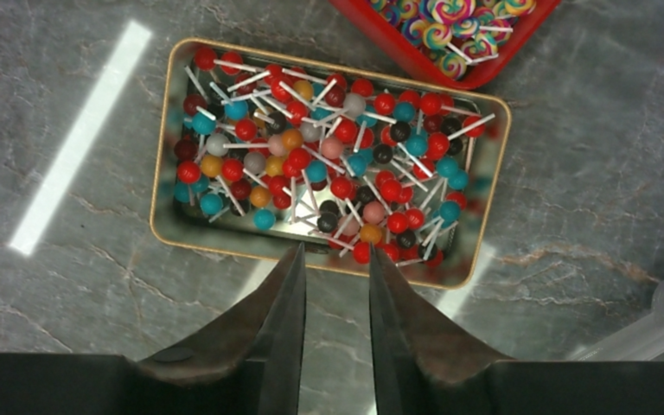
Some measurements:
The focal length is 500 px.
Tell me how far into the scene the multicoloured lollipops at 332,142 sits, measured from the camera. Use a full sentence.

The estimated depth of the multicoloured lollipops at 332,142 from the camera is 297 mm.

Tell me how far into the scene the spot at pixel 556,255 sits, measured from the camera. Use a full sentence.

The estimated depth of the spot at pixel 556,255 from the camera is 352 mm.

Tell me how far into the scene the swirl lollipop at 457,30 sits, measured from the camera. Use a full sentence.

The estimated depth of the swirl lollipop at 457,30 from the camera is 299 mm.

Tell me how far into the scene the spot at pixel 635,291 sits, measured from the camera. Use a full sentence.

The estimated depth of the spot at pixel 635,291 from the camera is 361 mm.

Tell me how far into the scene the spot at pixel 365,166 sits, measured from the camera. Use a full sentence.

The estimated depth of the spot at pixel 365,166 from the camera is 308 mm.

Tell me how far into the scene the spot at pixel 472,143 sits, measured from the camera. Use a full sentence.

The estimated depth of the spot at pixel 472,143 from the camera is 322 mm.

